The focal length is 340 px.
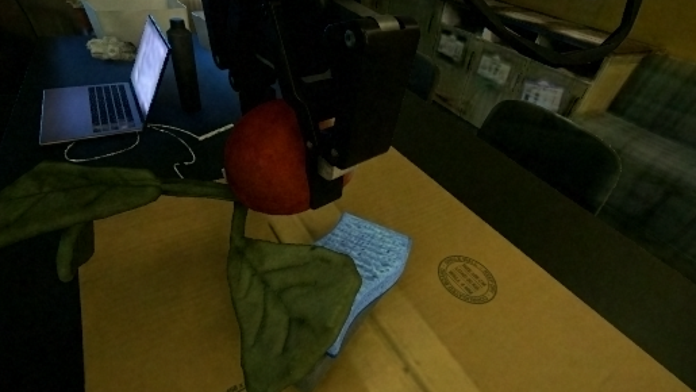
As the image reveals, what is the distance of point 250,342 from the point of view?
150 millimetres

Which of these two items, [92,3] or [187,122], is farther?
[92,3]

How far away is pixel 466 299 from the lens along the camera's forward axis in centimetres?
28.1

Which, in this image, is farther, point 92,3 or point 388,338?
point 92,3

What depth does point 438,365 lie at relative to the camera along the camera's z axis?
0.235 metres

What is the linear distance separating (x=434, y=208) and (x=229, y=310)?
230 mm

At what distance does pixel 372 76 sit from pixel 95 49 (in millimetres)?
1417

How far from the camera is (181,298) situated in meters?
0.261

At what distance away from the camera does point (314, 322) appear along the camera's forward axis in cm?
13.9

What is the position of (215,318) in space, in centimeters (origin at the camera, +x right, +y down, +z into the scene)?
(-9.6, 8.9, 25.0)

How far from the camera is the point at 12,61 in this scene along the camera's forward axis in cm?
141.0

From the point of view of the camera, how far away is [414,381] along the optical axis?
0.740ft

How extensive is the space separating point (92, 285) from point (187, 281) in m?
0.067

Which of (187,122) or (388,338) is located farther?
(187,122)

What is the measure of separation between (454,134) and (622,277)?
0.602 metres

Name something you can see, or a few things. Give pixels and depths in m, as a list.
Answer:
- laptop [83,114]: 0.928 m
- bottle [181,39]: 0.896 m
- bundled cloth [115,45]: 1.178 m
- radish plush [276,298]: 0.160 m

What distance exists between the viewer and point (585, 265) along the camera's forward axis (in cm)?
68.8

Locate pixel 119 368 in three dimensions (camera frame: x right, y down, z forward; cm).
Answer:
(-14.4, 10.9, 22.0)
